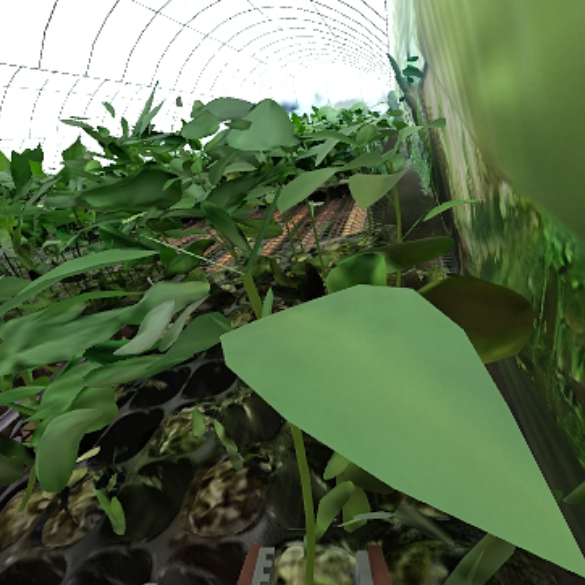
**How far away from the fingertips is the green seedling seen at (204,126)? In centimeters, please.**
Roughly 27.5 cm.

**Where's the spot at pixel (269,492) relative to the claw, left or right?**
Left.

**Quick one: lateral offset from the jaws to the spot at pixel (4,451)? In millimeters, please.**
Left by 114 mm.

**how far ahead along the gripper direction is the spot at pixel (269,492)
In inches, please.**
Roughly 2.0 in.

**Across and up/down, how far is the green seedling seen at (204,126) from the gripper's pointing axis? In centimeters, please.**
Left by 8.6 cm, up by 19.9 cm.

